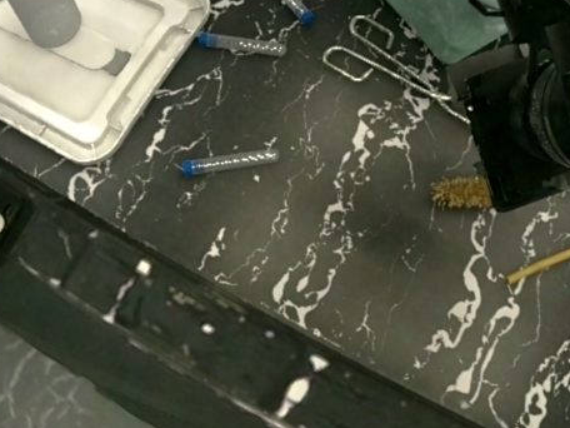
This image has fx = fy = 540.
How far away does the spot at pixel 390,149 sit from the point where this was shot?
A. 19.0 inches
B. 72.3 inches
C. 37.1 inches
A.
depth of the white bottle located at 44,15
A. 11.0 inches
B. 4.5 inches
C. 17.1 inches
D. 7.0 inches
C.
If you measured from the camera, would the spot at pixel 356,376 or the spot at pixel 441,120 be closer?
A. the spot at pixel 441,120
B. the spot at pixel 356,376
B.
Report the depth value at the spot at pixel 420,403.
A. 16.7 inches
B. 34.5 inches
A.
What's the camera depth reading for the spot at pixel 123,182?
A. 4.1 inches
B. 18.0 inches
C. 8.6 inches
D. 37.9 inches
B.
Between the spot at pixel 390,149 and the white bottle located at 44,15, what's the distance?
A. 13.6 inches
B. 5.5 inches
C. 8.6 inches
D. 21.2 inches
A.
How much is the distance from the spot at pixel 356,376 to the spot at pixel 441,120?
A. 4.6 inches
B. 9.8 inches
B.
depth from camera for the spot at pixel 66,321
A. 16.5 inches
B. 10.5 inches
A.
